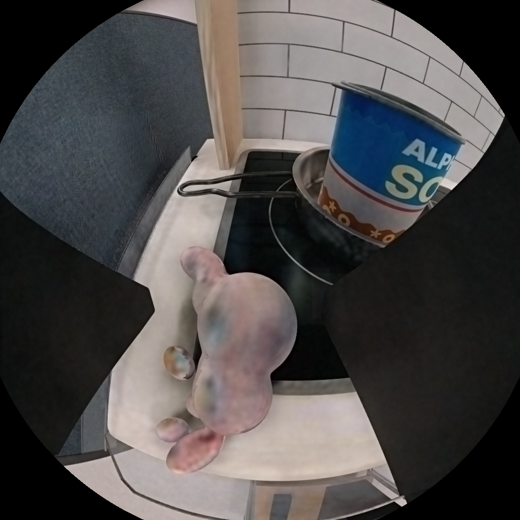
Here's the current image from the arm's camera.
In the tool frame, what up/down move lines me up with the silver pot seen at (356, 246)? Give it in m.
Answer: up: 0.017 m
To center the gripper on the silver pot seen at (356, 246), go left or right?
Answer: right
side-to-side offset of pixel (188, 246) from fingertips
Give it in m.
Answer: left: 0.033 m
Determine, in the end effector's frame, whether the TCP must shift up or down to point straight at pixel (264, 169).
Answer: up
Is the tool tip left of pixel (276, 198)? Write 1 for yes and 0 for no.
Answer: 1
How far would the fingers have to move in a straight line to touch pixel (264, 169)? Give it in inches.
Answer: approximately 4.7 in
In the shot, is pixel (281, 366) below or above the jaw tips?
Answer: below
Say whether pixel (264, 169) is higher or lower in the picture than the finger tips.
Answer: higher
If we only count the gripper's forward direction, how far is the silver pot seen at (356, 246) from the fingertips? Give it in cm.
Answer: approximately 1.9 cm
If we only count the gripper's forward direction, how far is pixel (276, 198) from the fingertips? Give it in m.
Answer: approximately 0.074 m
